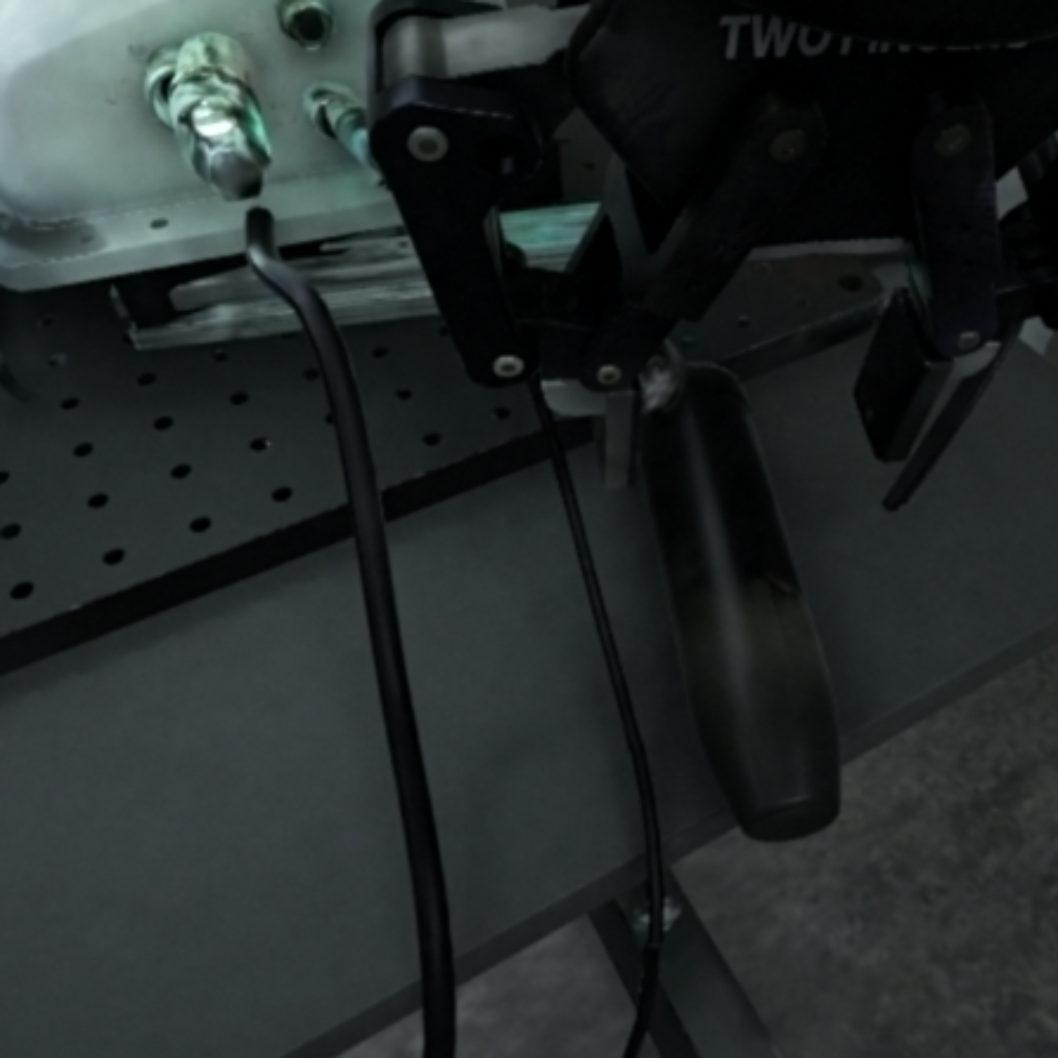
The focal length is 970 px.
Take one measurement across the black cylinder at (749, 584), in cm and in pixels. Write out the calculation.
Real span ≈ 3.8 cm
Opposite edges: (667, 605), (798, 572)
Apparent span = √((798 − 667)² + (605 − 572)²) = 135 px
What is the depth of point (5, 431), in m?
0.323
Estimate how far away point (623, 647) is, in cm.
29.3
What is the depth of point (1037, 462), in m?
0.347
